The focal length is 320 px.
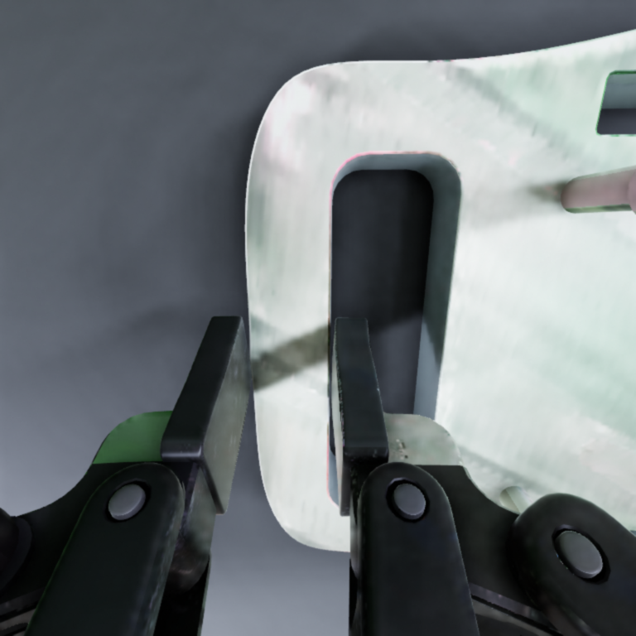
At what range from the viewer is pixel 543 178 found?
67 millimetres

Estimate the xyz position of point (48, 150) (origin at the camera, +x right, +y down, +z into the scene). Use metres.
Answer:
(-0.077, -0.048, 0.092)

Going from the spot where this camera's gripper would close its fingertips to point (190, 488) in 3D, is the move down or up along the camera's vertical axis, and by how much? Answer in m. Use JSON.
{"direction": "down", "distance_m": 0.016}

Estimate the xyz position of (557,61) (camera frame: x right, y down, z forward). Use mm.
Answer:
(46, -49, 61)

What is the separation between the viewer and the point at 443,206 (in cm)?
8.0

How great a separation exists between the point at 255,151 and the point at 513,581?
8.2 centimetres

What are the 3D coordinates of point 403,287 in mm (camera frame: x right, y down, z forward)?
(26, -9, 97)

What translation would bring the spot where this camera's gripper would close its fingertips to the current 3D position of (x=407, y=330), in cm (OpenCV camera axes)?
(3.5, -0.5, 1.6)

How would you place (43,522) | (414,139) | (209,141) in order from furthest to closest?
(209,141)
(414,139)
(43,522)

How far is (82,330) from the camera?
10.7 centimetres

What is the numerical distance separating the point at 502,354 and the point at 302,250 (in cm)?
5.5

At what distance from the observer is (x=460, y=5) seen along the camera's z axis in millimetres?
77

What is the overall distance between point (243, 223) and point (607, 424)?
0.367 feet

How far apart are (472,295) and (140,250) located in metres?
0.095

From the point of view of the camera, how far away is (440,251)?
8.2 cm

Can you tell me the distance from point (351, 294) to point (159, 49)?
83 millimetres

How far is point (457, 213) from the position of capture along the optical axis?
71mm

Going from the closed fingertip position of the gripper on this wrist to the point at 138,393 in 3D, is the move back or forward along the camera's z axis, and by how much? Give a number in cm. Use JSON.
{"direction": "forward", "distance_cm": 2.8}

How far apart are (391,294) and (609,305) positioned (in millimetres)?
51

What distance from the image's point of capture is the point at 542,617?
3.6cm

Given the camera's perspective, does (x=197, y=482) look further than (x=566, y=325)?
No

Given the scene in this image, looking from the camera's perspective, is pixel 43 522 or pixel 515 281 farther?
pixel 515 281

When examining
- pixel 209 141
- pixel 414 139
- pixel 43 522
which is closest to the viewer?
pixel 43 522

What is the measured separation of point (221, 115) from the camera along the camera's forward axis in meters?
0.087

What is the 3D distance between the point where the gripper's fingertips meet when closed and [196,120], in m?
0.068

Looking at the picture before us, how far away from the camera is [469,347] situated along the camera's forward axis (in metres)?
0.078
